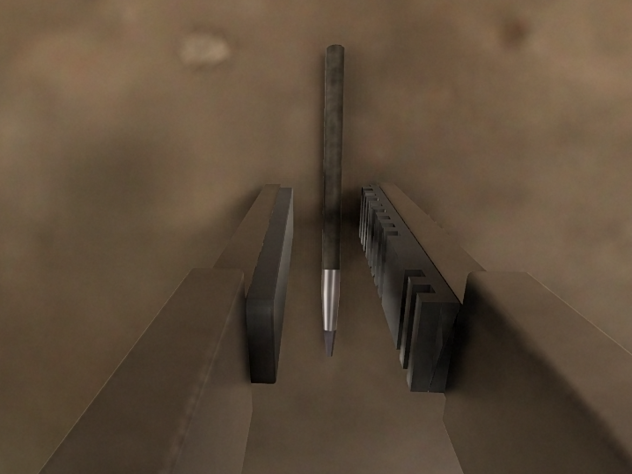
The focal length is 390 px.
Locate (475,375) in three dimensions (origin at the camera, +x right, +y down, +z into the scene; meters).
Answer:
(0.014, 0.013, 0.039)

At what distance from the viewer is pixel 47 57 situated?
0.311 feet

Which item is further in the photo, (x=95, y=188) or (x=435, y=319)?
(x=95, y=188)

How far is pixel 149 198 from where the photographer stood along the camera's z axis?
0.10 metres

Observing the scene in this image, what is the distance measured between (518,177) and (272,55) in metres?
0.07

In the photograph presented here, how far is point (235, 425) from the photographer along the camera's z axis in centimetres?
3.6

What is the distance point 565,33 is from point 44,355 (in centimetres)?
15.3

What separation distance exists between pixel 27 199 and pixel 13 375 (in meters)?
0.05

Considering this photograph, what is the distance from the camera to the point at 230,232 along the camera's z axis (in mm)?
98

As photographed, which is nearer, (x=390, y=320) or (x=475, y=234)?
(x=390, y=320)

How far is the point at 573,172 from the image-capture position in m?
0.10

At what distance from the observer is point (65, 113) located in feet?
0.31

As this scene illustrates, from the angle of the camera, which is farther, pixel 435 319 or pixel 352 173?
pixel 352 173

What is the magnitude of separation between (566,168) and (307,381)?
0.08 meters

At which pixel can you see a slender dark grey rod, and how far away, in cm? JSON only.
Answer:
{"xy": [331, 242], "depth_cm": 9.4}

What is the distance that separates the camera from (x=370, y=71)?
97mm

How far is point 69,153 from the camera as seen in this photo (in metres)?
0.10

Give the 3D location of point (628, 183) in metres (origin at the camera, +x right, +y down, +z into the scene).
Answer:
(0.069, -0.012, 0.100)
